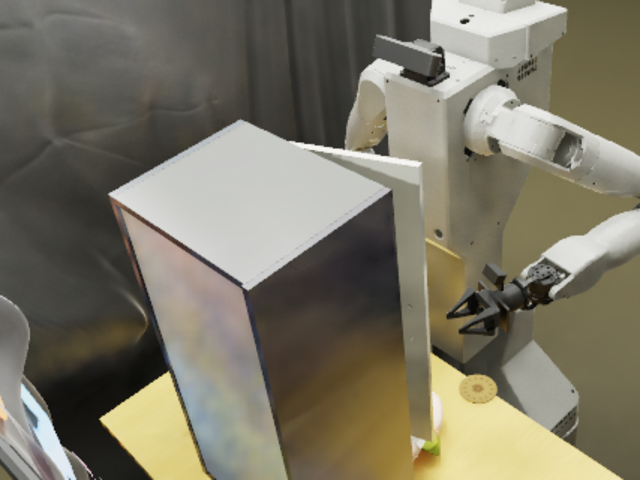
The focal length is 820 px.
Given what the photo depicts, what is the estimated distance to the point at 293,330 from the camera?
4.262 feet

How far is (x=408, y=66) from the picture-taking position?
1.72 m

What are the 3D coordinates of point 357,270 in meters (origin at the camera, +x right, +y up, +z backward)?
(0.062, -0.051, -1.359)

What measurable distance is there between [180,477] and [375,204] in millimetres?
1079

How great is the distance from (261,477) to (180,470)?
519mm

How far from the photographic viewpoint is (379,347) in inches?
59.15

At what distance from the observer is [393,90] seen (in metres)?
1.84

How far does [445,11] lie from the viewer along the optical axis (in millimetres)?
1868

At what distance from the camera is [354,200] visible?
1.33 metres

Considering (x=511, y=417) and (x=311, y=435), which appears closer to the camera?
(x=311, y=435)

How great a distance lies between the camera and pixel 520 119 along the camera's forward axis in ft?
5.73

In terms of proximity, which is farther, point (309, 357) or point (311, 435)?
point (311, 435)

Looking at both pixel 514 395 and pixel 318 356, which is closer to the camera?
pixel 318 356

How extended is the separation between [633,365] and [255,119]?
5.716 feet

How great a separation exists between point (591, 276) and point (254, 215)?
0.82m

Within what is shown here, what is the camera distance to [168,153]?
93.90 inches

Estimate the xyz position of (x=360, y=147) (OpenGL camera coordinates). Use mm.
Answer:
(116, 265, -2364)

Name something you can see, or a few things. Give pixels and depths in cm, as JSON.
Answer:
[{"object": "grey cabinet", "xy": [312, 243], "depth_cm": 125.3}, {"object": "round cork coaster", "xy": [487, 389], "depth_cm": 216.0}]
